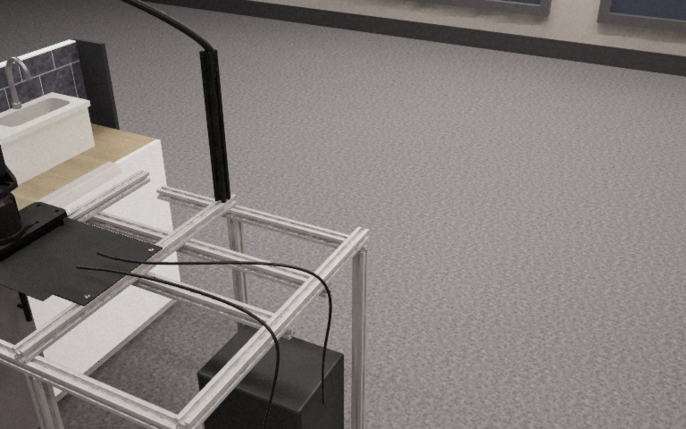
Prompt: Between the surface at x=299, y=374 and the surface at x=431, y=352, which is further from where the shot was taken?
Response: The surface at x=431, y=352

Prompt: What's the distance from my viewpoint to the surface at x=560, y=419? I need it in meters. A rough figure will do.
Response: About 1.6 m

Prompt: In this picture, how far from the camera is the surface at x=374, y=176? I need it in meters. A rough figure will do.
Response: About 2.6 m

Prompt: I'd like the distance from the camera to the surface at x=672, y=307. I need it in meters. A rough figure will do.
Response: About 1.9 m

